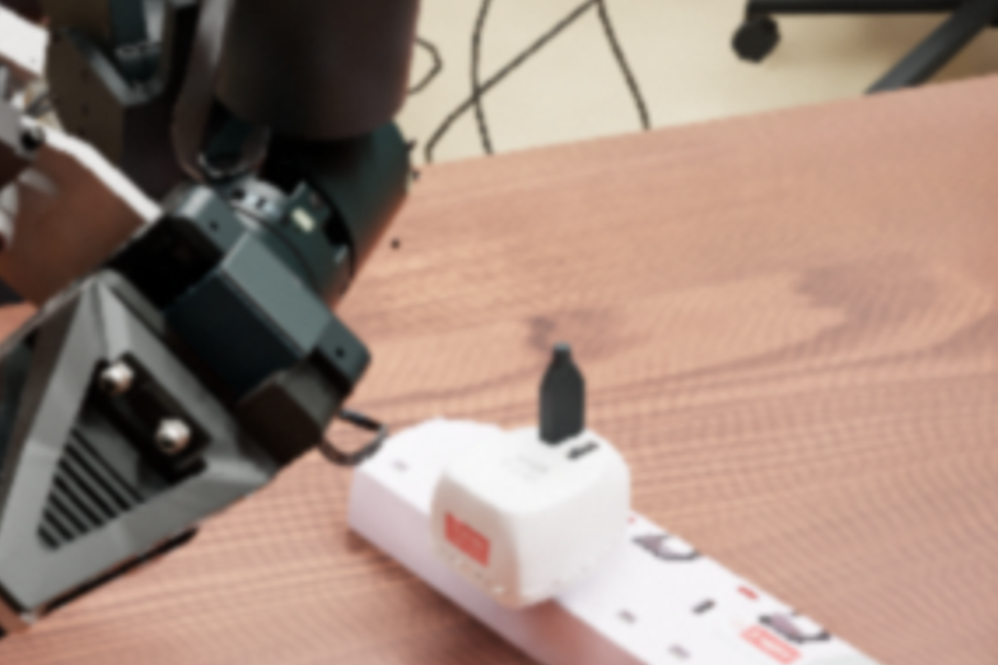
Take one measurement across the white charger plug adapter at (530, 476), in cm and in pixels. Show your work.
Actual span ≈ 5.3 cm
Edge pixels: (487, 438), (612, 549)
Span in the image = √((612 − 487)² + (549 − 438)²) = 167 px
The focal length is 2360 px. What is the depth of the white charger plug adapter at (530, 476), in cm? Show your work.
Depth = focal length × actual span ÷ span in the image = 2360 × 5.3 ÷ 167 = 74.9 cm
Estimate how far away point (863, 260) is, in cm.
100.6
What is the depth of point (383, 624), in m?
0.778
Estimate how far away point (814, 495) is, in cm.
84.5
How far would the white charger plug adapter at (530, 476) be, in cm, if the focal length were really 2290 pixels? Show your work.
Depth = focal length × actual span ÷ span in the image = 2290 × 5.3 ÷ 167 = 72.7 cm
